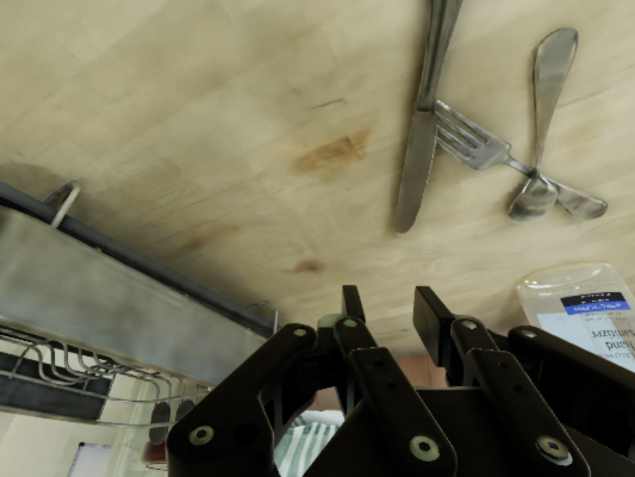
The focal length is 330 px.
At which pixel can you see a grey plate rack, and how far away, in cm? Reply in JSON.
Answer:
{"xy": [5, 255], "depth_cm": 20.0}

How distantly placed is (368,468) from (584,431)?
0.077 metres

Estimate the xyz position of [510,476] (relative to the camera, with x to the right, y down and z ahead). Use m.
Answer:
(0.039, 0.047, 0.066)

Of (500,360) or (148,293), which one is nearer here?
(500,360)

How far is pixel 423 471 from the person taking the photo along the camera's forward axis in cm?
6.1

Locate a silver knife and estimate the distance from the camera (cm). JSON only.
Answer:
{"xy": [443, 11], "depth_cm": 16.5}

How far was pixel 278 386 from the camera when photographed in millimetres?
97

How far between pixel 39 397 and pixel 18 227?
0.368m

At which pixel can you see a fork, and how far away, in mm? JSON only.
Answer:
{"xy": [490, 158], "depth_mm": 229}

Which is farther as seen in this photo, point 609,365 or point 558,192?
point 558,192

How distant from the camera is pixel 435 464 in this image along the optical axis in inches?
2.42

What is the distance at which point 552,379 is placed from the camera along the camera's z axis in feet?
0.371

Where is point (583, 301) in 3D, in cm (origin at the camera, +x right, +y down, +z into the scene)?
(26.7, 6.3, 32.9)

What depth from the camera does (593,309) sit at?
322mm

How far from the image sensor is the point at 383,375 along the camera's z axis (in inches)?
3.40

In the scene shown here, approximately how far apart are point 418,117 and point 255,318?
287mm

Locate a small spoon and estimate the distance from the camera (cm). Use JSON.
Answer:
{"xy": [560, 53], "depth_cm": 18.5}

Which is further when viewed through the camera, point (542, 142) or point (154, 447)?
point (154, 447)

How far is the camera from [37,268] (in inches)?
8.31

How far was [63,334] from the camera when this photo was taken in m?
0.212

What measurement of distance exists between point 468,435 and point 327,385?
0.170 feet
